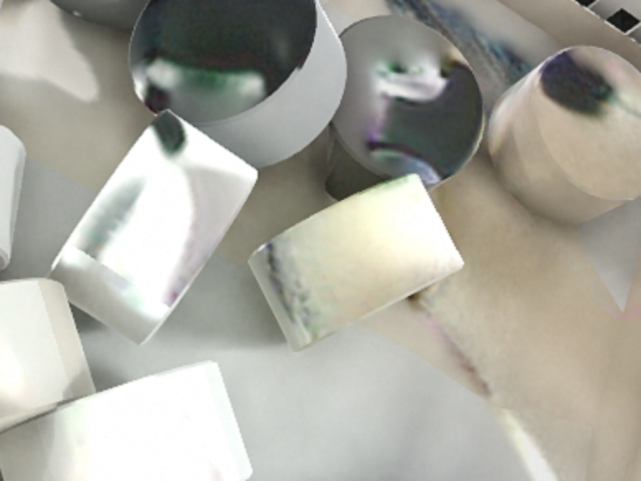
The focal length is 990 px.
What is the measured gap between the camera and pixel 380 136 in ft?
0.93

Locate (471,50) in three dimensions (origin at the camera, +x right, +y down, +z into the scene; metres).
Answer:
(0.052, -0.066, 0.340)

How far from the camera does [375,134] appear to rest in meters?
0.28

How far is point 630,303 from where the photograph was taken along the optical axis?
0.34m

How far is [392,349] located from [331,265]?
0.06 m

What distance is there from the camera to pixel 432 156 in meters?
0.29

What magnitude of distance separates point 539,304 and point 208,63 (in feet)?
0.45

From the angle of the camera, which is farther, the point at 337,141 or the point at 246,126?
the point at 337,141

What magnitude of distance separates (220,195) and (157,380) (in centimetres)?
4.6

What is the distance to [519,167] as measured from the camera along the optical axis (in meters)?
0.32

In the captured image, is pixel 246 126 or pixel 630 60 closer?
pixel 246 126

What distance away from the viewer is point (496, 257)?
0.32 m

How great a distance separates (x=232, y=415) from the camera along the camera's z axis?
0.24 metres

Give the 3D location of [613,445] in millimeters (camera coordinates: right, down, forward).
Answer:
(94, 66, 315)

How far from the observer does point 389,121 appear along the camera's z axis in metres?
0.29

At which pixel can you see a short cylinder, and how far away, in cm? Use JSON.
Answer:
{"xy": [246, 33], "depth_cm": 26.1}

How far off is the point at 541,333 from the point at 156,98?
145 mm

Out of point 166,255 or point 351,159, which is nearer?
point 166,255
